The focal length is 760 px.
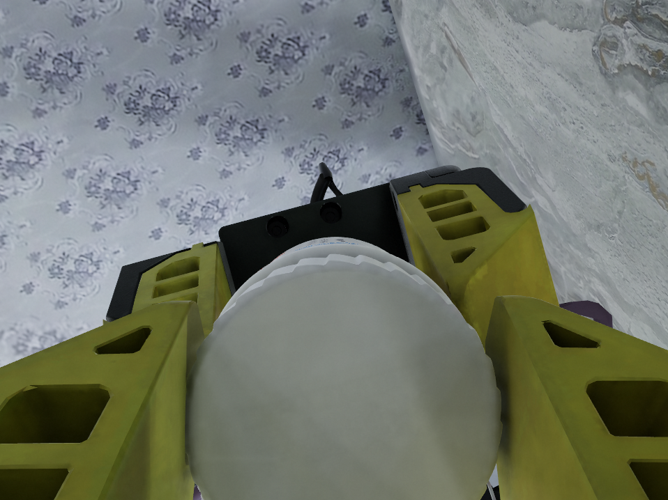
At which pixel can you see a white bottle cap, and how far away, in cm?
(294, 400), 9.5 cm

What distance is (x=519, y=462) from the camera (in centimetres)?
9.1

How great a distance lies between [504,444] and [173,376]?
0.142 ft

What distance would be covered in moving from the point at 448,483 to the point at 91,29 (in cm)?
64.3

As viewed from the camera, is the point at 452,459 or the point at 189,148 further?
the point at 189,148

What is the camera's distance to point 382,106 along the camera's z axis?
2.447ft

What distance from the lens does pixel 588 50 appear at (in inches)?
15.20

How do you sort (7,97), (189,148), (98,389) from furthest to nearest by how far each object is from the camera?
(189,148) > (7,97) > (98,389)

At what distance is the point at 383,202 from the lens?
0.216 meters

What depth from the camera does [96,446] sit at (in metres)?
0.071

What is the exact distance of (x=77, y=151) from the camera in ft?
2.251

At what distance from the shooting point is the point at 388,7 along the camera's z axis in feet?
2.346

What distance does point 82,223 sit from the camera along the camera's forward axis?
0.708 meters

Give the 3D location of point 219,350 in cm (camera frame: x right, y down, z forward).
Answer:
(-1.4, 1.3, 9.5)

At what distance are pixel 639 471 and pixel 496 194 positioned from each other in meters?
0.114

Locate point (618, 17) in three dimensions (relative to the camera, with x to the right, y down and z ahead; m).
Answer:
(0.133, -0.108, 0.350)

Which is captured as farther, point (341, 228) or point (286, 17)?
point (286, 17)
